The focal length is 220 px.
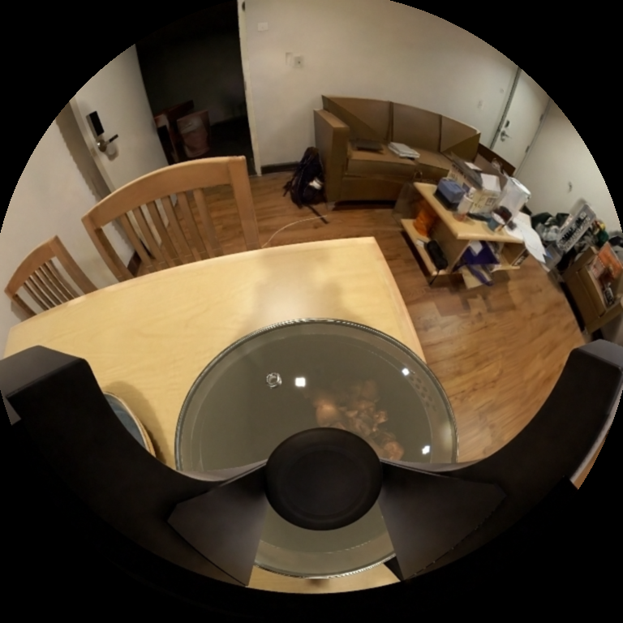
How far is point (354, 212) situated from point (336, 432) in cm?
173.3

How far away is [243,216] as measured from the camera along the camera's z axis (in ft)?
1.440

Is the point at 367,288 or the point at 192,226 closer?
the point at 367,288

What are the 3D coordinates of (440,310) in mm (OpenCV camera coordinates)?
(774, -7, 1179)

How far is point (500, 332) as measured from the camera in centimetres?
110.6

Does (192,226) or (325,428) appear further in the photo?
(192,226)

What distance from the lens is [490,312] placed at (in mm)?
1176

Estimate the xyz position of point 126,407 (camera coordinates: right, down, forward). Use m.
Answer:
(-0.226, 0.118, 0.186)

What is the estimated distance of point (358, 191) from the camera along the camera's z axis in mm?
1503

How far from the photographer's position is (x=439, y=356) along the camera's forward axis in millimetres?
1044

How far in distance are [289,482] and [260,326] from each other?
0.722ft

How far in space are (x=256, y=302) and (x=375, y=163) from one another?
1.534 meters

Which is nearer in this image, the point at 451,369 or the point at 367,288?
the point at 367,288

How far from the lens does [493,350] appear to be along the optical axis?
1047mm

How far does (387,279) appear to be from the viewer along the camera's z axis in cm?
31.9

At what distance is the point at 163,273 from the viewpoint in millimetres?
324

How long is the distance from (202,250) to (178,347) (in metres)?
0.353
